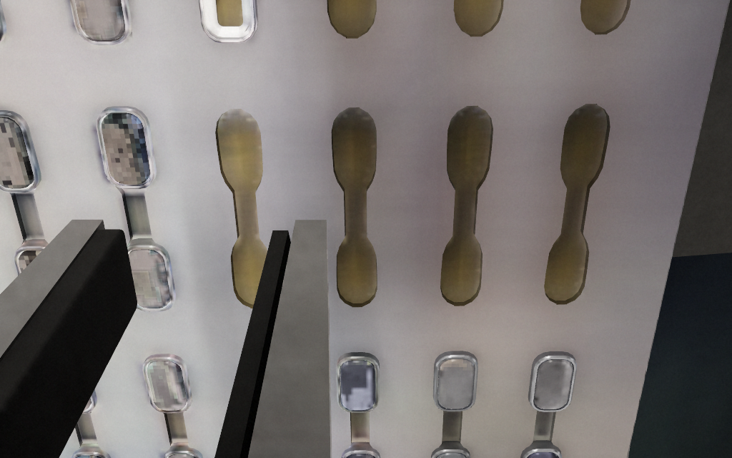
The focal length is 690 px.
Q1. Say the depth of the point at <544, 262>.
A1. approximately 5.2 in

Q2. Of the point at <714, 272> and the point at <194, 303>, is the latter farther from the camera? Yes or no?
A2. no

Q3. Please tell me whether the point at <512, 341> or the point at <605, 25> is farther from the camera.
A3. the point at <512, 341>

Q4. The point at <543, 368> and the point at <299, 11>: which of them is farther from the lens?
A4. the point at <543, 368>

